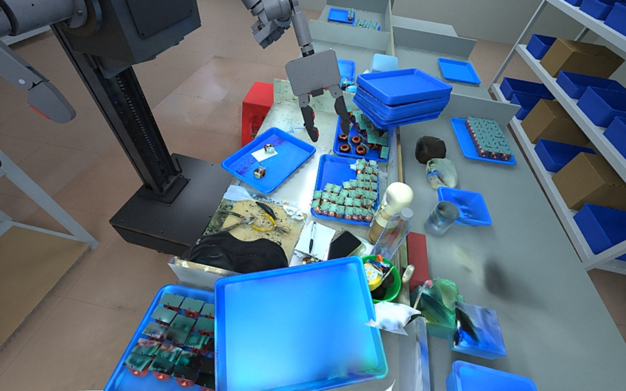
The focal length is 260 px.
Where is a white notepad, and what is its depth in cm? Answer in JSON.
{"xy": [323, 242], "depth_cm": 84.5}
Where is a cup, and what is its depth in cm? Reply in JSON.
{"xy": [440, 215], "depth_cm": 84.4}
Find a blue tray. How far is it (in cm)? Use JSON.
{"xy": [242, 159], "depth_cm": 107.2}
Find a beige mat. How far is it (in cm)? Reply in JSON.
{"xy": [288, 241], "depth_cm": 84.6}
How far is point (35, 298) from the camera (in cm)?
125.5
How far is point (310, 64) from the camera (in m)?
0.883
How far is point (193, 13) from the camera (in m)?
0.807
